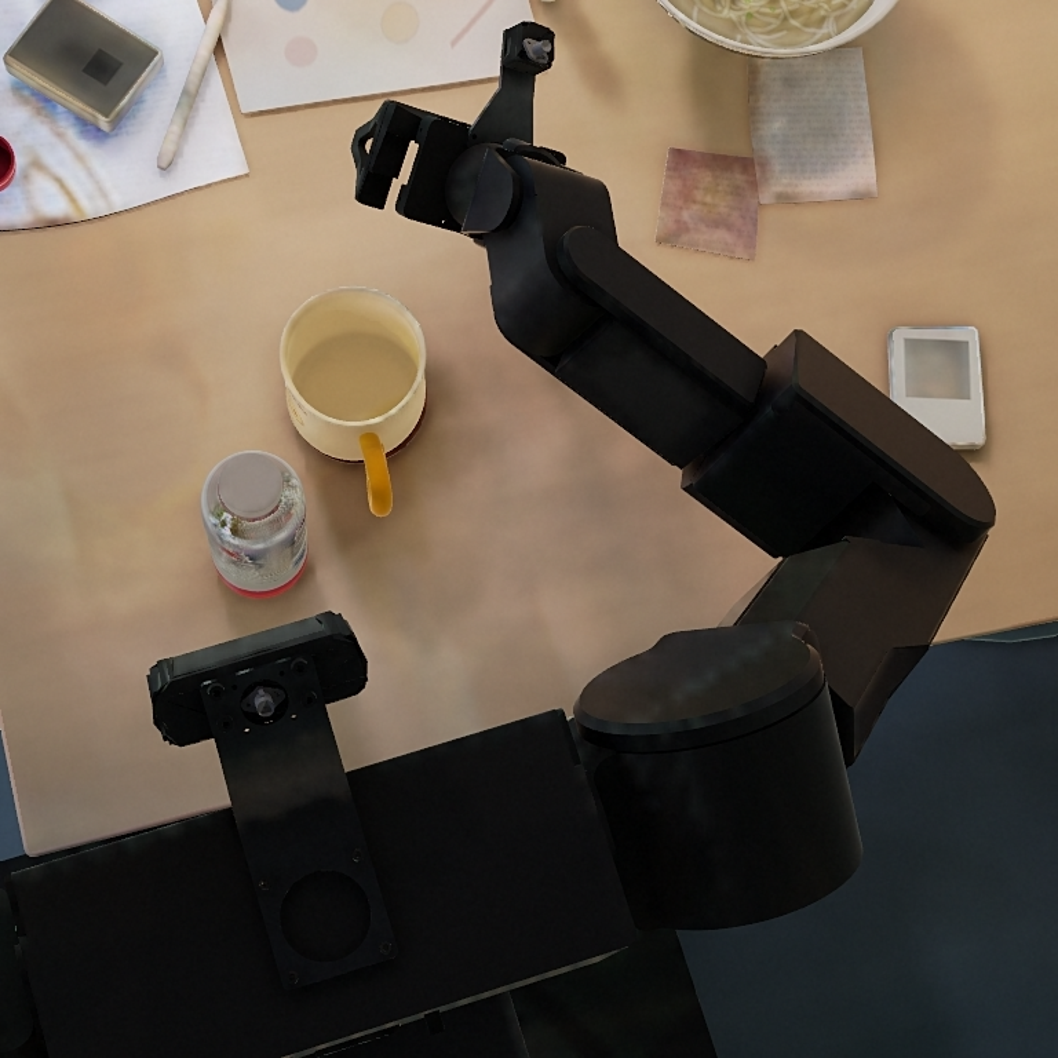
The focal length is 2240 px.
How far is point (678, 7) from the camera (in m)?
1.548
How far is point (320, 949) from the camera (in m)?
0.986
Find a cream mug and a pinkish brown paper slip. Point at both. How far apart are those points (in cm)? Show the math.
Cream mug: at (345, 339), depth ≈ 154.0 cm
Pinkish brown paper slip: at (722, 216), depth ≈ 159.6 cm
Gap across the image ≈ 28.0 cm
Depth gap = 159.6 - 154.0 = 5.6 cm
Total distance = √(gap across the image² + depth gap²) = √(28.0² + 5.6²) = 28.6 cm
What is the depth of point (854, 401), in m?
1.346
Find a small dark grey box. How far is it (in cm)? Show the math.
Position in the image: (94, 84)
Edge pixels: (27, 24), (140, 96)
Size in the image = √((140 - 27)² + (96 - 24)²) = 134 px
Actual size ≈ 9.3 cm
Distance = focal length · actual size / size in the image = 2240 · 9.3 / 134 = 155.5 cm
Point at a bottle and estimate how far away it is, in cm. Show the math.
Position in the image: (239, 533)
Edge pixels: (205, 527), (307, 520)
Size in the image = √((307 - 205)² + (527 - 520)²) = 102 px
Actual size ≈ 6.4 cm
Distance = focal length · actual size / size in the image = 2240 · 6.4 / 102 = 140.5 cm
